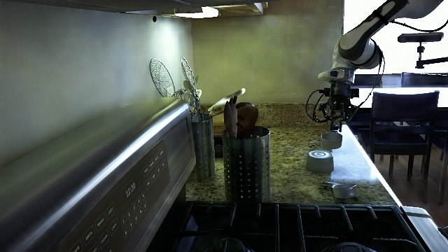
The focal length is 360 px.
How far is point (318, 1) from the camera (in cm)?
144.7
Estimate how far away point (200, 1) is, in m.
0.636
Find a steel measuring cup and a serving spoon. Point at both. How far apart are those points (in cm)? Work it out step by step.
Steel measuring cup: at (330, 141), depth ≈ 122.0 cm
Serving spoon: at (240, 92), depth ≈ 105.1 cm
Offset in the image plane ≈ 34.7 cm
Depth offset = 122.0 - 105.1 = 16.9 cm
Distance = √(offset in the image plane² + depth offset²) = √(34.7² + 16.9²) = 38.6 cm
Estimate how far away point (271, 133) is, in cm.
149.4
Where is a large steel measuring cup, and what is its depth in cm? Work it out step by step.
Position in the image: (323, 164)
Edge pixels: (306, 161), (333, 161)
Apparent size = 333 - 306 = 27 px
True size ≈ 8.0 cm
Distance = focal length × true size / apparent size = 360 × 8.0 / 27 = 106.7 cm
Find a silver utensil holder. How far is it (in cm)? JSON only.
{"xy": [243, 176], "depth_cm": 87.2}
